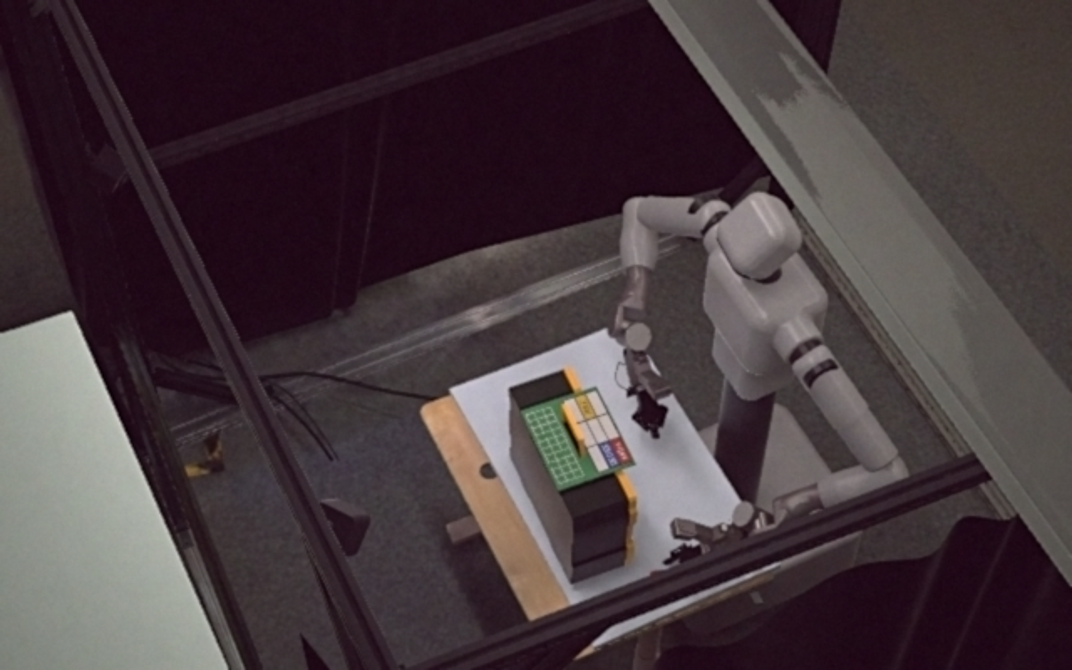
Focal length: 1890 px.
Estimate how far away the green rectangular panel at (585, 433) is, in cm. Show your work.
True size ≈ 19.2 cm
Edges: (541, 455), (614, 420)
Apparent size = sqrt((614 - 541)^2 + (455 - 420)^2) = 81 px
Depth = focal length * true size / apparent size = 1890 * 19.2 / 81 = 448.0 cm
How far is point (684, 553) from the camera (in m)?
4.40
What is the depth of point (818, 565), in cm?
497.6
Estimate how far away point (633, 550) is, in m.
4.38
